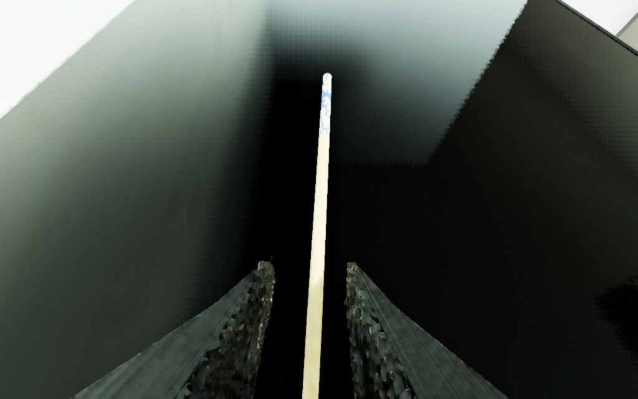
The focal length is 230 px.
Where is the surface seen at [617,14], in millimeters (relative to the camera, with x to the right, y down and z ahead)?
(885, -549, 689)

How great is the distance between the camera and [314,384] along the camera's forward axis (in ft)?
0.272

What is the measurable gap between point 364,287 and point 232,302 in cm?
4.0

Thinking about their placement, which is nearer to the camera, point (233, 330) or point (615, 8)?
point (233, 330)

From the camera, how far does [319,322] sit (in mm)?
94

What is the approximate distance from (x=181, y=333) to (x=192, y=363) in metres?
0.010

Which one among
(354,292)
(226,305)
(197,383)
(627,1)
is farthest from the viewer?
(627,1)

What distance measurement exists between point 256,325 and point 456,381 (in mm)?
62

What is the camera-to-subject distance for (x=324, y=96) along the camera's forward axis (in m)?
0.175

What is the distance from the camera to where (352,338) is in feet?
0.275

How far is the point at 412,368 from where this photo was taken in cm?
4.3

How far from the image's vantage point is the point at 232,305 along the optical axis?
0.063 meters

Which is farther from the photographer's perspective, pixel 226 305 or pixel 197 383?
pixel 226 305

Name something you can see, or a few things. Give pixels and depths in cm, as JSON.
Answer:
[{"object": "chopstick", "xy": [314, 277], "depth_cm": 10.3}]

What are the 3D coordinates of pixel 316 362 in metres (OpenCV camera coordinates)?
(-0.001, 0.061, 0.087)

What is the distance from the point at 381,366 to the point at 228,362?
0.113 feet

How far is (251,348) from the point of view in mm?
76

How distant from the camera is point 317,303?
0.318ft
